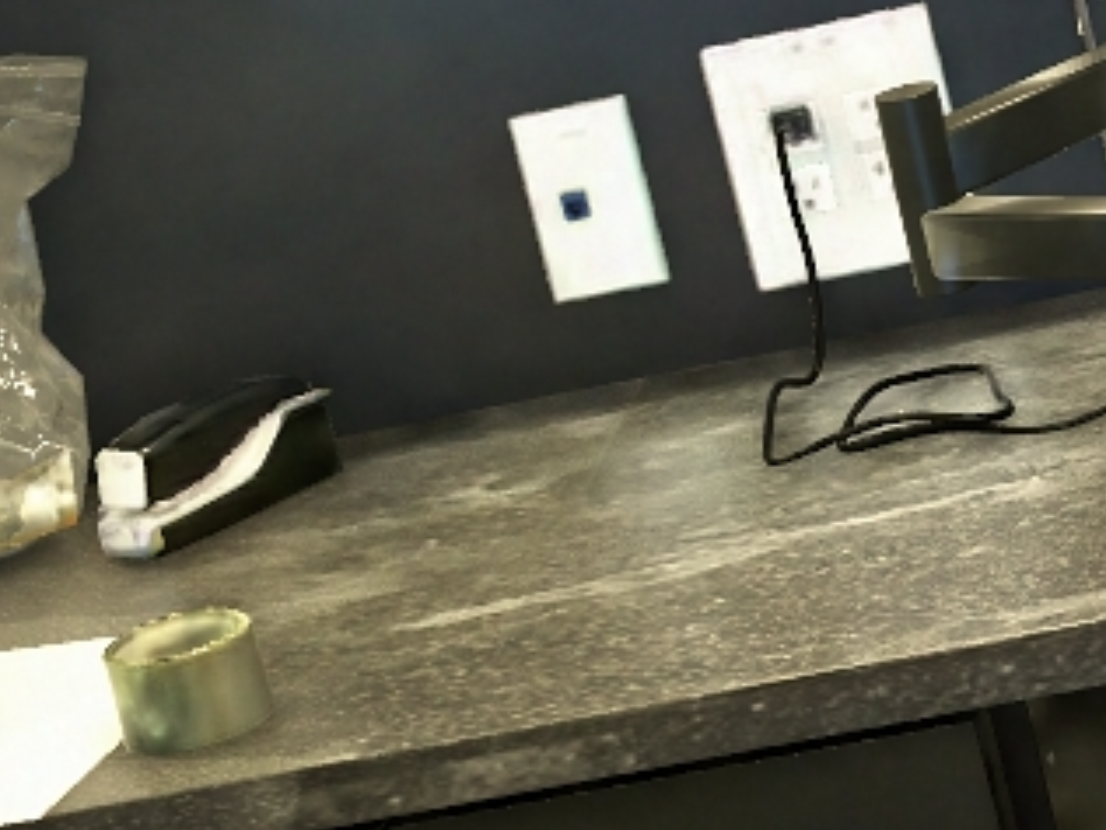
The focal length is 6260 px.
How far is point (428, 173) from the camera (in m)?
3.688
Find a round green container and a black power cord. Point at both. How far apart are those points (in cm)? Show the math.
Round green container: at (176, 656), depth ≈ 318.4 cm
Black power cord: at (939, 422), depth ≈ 343.8 cm
Offset in the image plane ≈ 40.0 cm
Depth offset = 343.8 - 318.4 = 25.4 cm
Distance = √(offset in the image plane² + depth offset²) = √(40.0² + 25.4²) = 47.4 cm
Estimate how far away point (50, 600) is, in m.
3.536
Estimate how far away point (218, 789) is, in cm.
313.5
